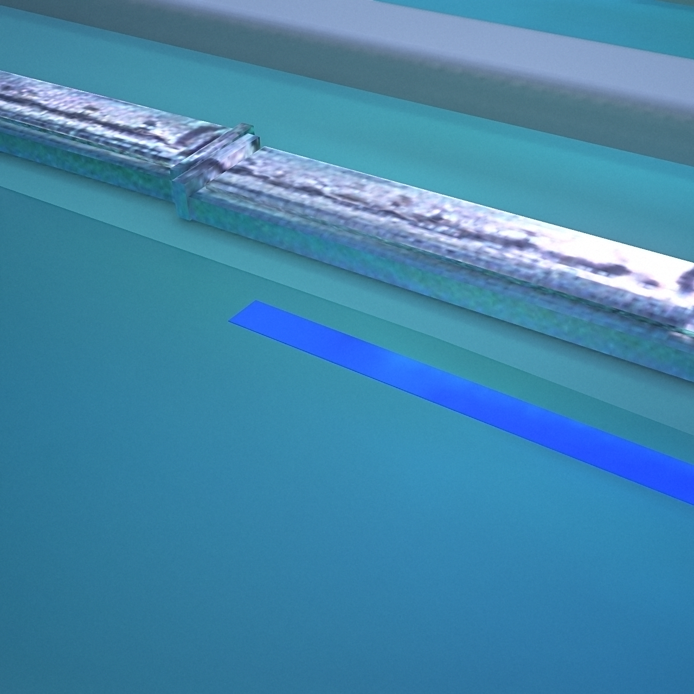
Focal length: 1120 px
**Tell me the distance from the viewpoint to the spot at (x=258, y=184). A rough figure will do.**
36 cm

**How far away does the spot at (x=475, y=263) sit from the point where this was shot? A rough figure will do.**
32 cm

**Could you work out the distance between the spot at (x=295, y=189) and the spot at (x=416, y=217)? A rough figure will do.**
4 cm

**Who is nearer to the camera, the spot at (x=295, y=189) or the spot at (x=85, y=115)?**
the spot at (x=295, y=189)

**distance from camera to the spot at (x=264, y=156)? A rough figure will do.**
38 cm

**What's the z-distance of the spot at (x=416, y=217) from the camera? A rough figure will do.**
34 cm

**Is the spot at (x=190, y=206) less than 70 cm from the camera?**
yes

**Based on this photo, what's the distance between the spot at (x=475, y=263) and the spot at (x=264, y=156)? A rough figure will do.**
10 cm

